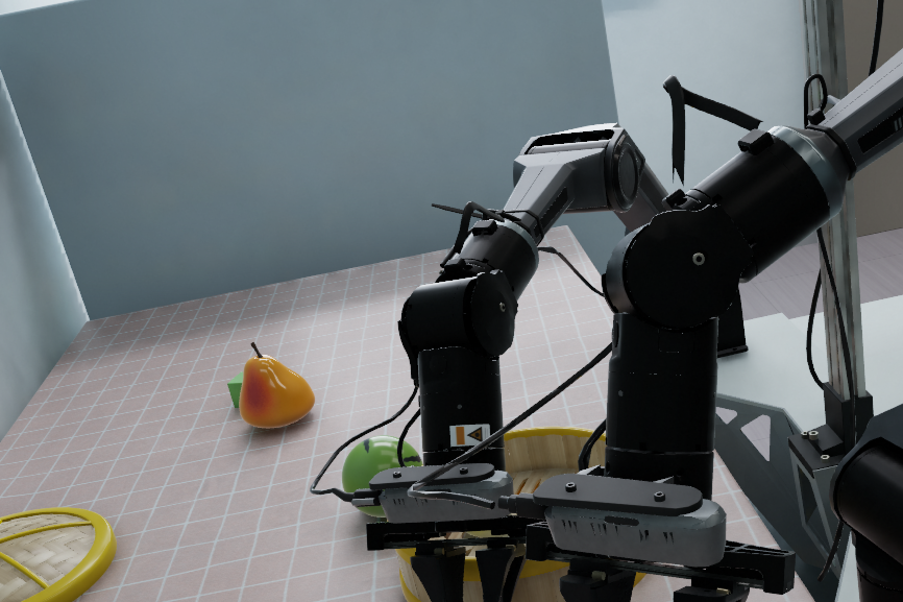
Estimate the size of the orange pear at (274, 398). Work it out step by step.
Actual span ≈ 7.8 cm
Opposite edges: (243, 377), (301, 418)
Span in pixels = √((301 - 243)² + (418 - 377)²) = 71 px
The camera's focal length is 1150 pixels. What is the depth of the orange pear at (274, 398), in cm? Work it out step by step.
Distance from the camera = focal length × actual span / span in pixels = 1150 × 7.8 / 71 = 126.3 cm
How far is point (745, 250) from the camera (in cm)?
57.6
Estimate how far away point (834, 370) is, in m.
1.005
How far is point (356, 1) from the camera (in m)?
1.711
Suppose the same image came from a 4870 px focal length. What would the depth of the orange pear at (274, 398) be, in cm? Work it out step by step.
Distance from the camera = focal length × actual span / span in pixels = 4870 × 7.8 / 71 = 535.0 cm
